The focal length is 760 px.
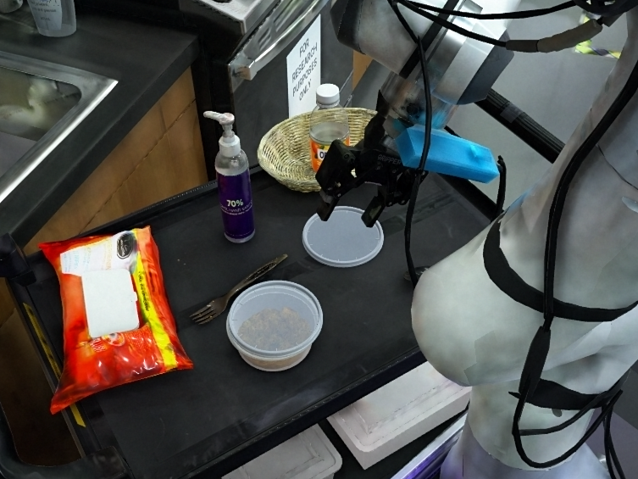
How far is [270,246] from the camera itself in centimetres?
111.5

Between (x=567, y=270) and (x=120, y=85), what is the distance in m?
1.025

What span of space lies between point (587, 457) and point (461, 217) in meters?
0.473

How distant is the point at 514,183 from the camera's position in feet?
7.999

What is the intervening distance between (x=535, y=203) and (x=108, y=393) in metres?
0.628

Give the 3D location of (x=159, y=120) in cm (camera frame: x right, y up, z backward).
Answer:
(-30.2, 22.5, -144.7)

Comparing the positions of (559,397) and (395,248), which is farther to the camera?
(395,248)

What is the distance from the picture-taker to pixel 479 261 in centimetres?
54.6

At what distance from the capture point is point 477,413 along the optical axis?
71.0 cm

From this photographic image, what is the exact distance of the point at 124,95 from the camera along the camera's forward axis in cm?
131.5

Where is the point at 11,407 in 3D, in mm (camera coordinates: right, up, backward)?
(-498, -272, -1235)

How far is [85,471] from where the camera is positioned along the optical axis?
796mm

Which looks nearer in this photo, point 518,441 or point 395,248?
point 518,441

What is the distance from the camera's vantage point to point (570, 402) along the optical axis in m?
0.643

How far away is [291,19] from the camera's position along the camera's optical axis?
1.728 m

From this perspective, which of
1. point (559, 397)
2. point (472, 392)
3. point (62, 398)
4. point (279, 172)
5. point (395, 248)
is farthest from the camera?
point (279, 172)

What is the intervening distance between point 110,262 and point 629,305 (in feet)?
2.356
